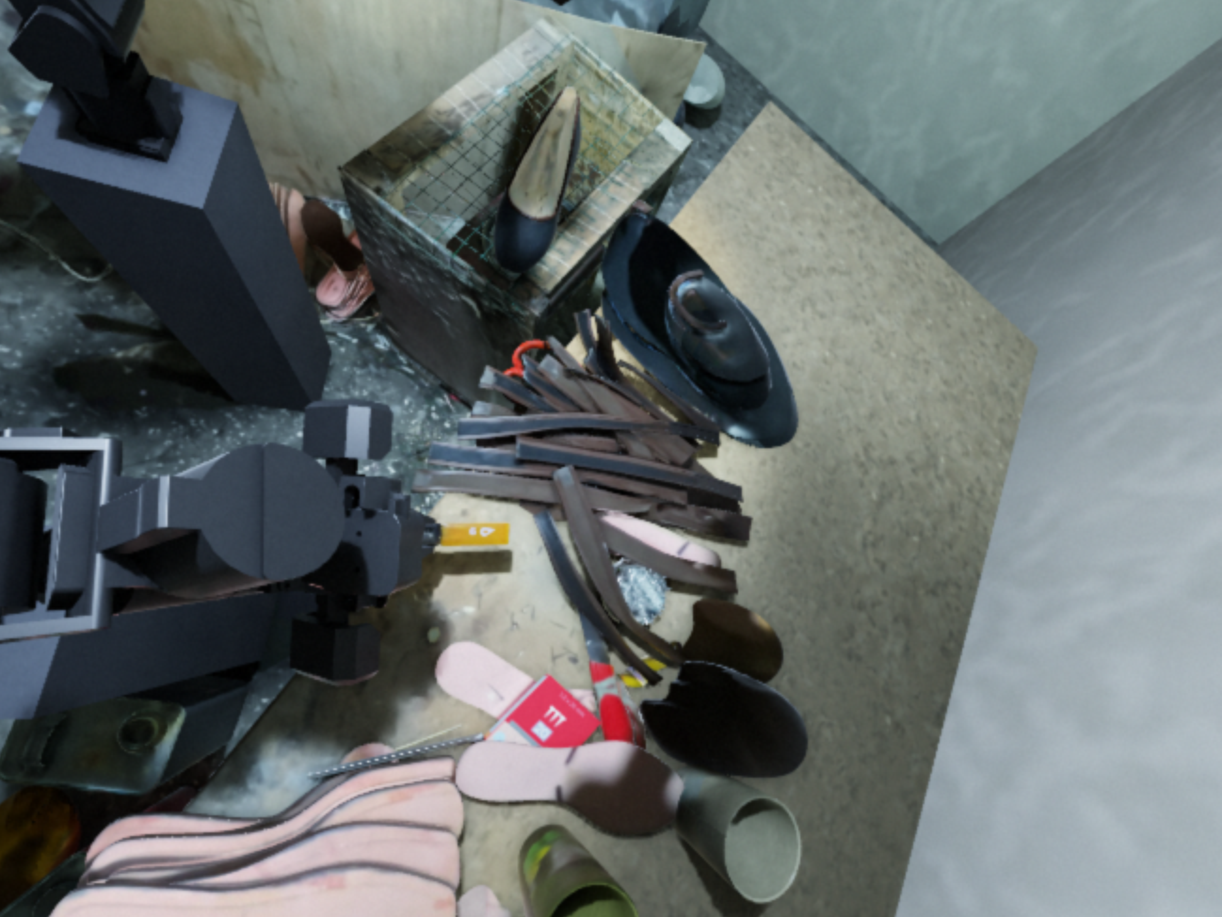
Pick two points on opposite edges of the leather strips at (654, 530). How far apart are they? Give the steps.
True span ~ 9.8 cm
Edges: (646, 568), (665, 482)
Apparent span = sqrt((665 - 646)**2 + (568 - 482)**2) = 88 px
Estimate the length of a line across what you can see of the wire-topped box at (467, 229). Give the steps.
True span ~ 58.1 cm
Edges: (389, 338), (595, 54)
Apparent span = sqrt((595 - 389)**2 + (338 - 54)**2) = 351 px
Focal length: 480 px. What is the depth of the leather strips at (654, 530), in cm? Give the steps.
Distance from the camera = focal length * true span / apparent span = 480 * 9.8 / 88 = 53.5 cm
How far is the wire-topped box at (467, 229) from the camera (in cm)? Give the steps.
Distance from the camera = focal length * true span / apparent span = 480 * 58.1 / 351 = 79.5 cm
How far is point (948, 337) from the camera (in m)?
0.803
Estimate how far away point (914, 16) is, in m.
1.315
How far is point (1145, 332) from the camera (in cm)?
78.7
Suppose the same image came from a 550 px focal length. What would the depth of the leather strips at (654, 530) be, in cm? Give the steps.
Distance from the camera = focal length * true span / apparent span = 550 * 9.8 / 88 = 61.2 cm
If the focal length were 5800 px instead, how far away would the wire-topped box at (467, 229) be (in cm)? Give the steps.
Distance from the camera = focal length * true span / apparent span = 5800 * 58.1 / 351 = 960.1 cm
